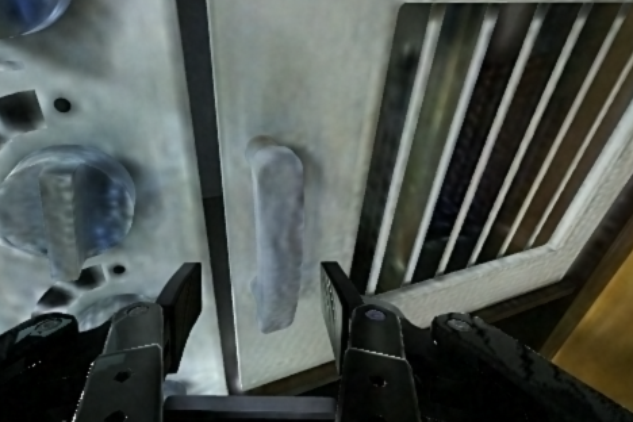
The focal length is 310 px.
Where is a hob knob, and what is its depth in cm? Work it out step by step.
Location: (83, 196)
Opposite edges: (21, 250), (113, 158)
Size in the image = √((113 − 21)² + (250 − 158)²) = 130 px
True size ≈ 4.1 cm
Depth = focal length × true size / size in the image = 310 × 4.1 / 130 = 9.8 cm
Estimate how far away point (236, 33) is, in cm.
10.4
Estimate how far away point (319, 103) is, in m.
0.13
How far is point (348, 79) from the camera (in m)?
0.13
